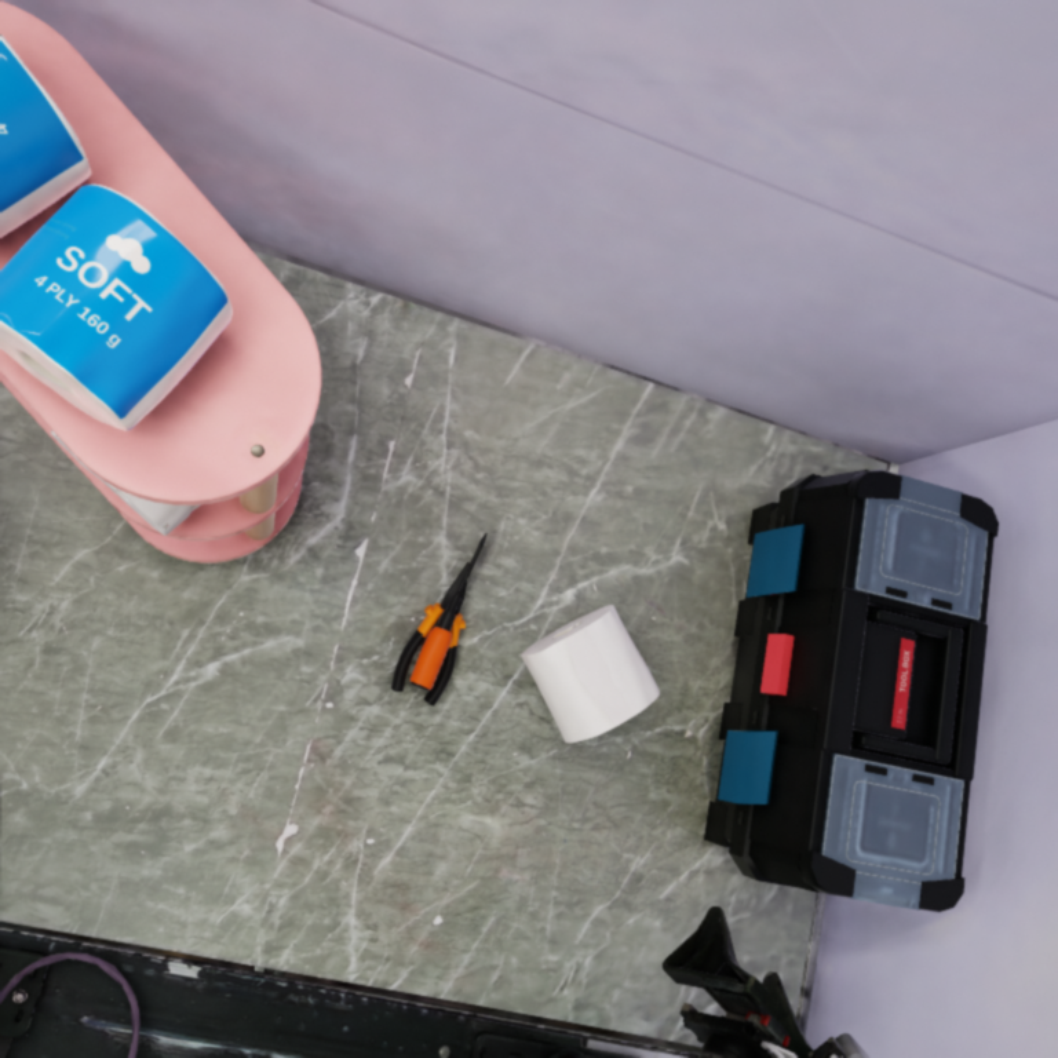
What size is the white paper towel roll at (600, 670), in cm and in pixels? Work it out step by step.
Actual span: about 10.7 cm
Endpoints: (544, 700), (637, 651)
Span in pixels = sqrt((637 - 544)^2 + (700 - 651)^2) = 105 px
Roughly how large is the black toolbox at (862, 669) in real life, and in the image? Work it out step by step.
Actual span: about 40.6 cm
Endpoints: (829, 895), (892, 472)
Span in pixels = sqrt((892 - 829)^2 + (895 - 472)^2) = 428 px
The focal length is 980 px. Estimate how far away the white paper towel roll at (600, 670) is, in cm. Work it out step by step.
Depth = focal length * actual span / span in pixels = 980 * 10.7 / 105 = 99.9 cm
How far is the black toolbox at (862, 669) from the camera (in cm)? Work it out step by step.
Depth = focal length * actual span / span in pixels = 980 * 40.6 / 428 = 93.0 cm
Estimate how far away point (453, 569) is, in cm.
105.3
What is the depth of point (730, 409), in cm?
118.9
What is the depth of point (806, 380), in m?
1.069
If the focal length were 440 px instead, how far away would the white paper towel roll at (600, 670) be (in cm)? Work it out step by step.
Depth = focal length * actual span / span in pixels = 440 * 10.7 / 105 = 44.8 cm
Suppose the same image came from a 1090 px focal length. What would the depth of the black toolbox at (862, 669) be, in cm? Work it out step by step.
Depth = focal length * actual span / span in pixels = 1090 * 40.6 / 428 = 103.4 cm
